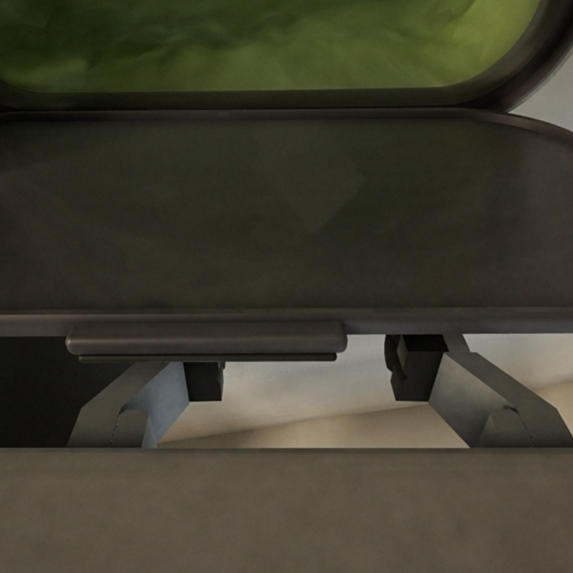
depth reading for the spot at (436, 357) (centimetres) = 11
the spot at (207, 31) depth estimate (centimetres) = 25
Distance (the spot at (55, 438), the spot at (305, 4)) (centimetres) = 28
